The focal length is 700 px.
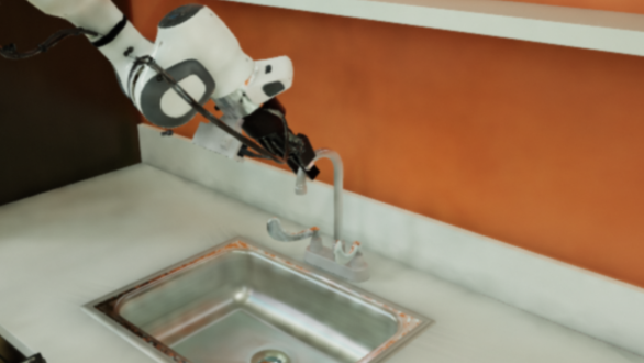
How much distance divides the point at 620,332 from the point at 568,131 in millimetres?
318

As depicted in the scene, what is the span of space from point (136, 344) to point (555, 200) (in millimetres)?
690

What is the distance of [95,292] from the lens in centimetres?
123.6

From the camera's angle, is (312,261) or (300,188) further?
(312,261)

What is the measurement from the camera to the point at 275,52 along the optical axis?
141.9cm

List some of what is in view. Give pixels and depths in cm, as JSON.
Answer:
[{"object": "faucet handle", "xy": [312, 232], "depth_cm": 131.1}, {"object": "faucet spout", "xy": [330, 155], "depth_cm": 121.2}]

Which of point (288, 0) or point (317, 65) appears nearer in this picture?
point (288, 0)

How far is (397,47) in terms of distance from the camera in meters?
1.213

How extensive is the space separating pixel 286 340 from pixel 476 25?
687 mm

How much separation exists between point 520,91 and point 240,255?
2.058ft

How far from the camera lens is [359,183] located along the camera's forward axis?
53.70 inches

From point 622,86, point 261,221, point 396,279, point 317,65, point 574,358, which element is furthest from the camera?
point 261,221

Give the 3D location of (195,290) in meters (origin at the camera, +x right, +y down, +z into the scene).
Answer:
(-0.243, 0.209, 1.334)

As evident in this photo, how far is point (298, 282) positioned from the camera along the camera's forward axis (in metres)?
1.303

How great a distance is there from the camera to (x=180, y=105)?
3.266ft

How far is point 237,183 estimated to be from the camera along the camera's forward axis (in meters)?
1.595

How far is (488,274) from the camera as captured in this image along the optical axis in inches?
47.24

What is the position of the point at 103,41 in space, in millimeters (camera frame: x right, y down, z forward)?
(-322, -207, 1030)
